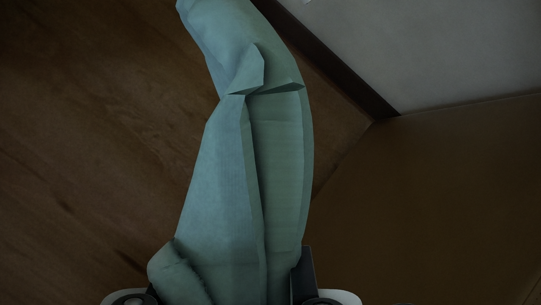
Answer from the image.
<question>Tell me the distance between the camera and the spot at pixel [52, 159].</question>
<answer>Somewhere near 99.8 cm.</answer>
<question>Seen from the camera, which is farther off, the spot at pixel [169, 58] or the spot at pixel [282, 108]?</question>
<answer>The spot at pixel [169, 58] is deeper.</answer>
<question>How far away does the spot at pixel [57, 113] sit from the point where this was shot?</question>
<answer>Close to 100.1 cm.</answer>
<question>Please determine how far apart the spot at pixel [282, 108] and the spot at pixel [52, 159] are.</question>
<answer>Straight line: 92.3 cm.</answer>
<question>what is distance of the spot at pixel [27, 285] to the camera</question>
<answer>98.4 cm, roughly.</answer>
